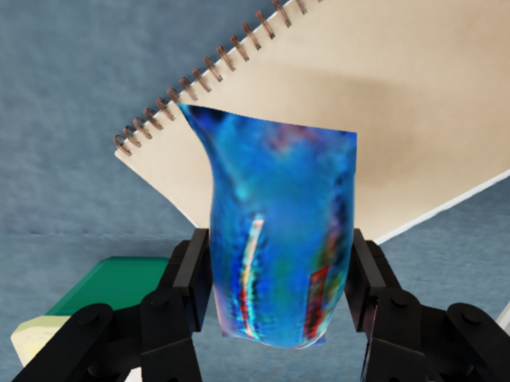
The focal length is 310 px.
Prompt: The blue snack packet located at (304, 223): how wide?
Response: Roughly 5.3 centimetres.

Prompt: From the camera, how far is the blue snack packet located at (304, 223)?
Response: The depth is 10.4 centimetres.

